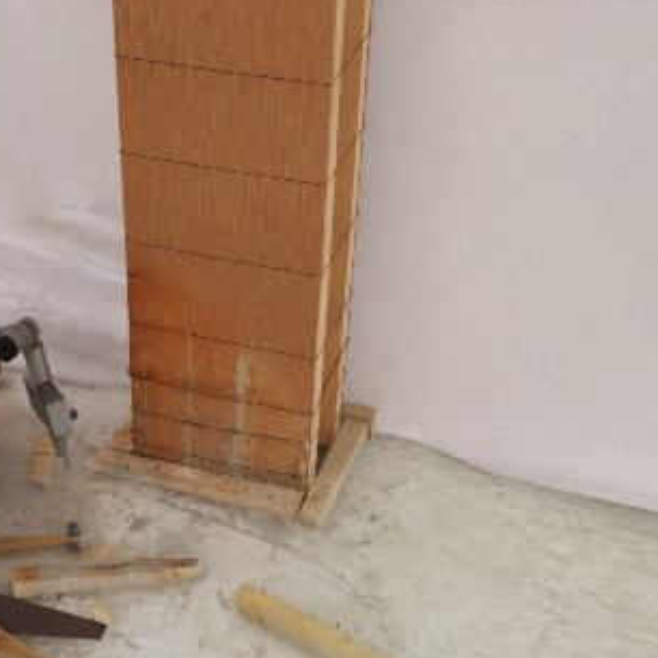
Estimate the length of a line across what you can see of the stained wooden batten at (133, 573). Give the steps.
Real size ~ 37.5 cm
Opposite edges: (13, 583), (200, 569)
Size in pixels = sqrt((200 - 13)**2 + (583 - 569)**2) = 188 px
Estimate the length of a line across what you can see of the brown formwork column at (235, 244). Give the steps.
Real size ~ 46.9 cm
Opposite edges: (125, 244), (355, 244)
Size in pixels = 355 - 125 = 230 px
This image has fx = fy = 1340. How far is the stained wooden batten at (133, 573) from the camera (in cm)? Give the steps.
Distance from the camera = focal length * real size / size in pixels = 1340 * 37.5 / 188 = 267.3 cm
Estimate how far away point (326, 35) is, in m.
2.23
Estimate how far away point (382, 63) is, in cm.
259.1
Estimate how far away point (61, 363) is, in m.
3.30
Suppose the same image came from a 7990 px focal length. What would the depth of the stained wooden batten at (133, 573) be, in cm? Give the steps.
Distance from the camera = focal length * real size / size in pixels = 7990 * 37.5 / 188 = 1593.8 cm
